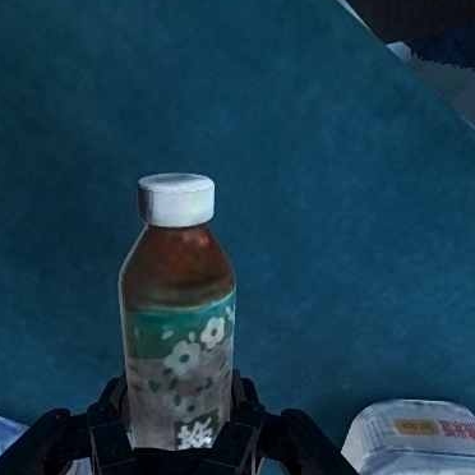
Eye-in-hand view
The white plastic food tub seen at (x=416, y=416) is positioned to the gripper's right.
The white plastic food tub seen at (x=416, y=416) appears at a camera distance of 35.1 centimeters.
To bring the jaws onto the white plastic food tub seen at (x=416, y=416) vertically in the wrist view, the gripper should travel 9.8 centimeters down.
